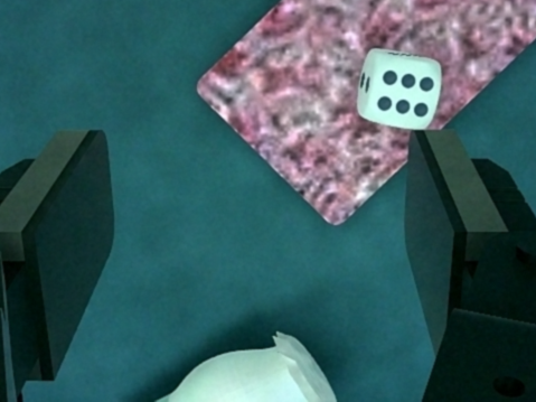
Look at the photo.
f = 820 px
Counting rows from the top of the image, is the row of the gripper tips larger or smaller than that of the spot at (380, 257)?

smaller

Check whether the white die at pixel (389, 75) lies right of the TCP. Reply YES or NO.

YES

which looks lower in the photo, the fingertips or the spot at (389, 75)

the fingertips

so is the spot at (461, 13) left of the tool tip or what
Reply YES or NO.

NO

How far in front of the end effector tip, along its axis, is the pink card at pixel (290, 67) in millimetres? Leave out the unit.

87

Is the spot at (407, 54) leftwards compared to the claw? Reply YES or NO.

NO

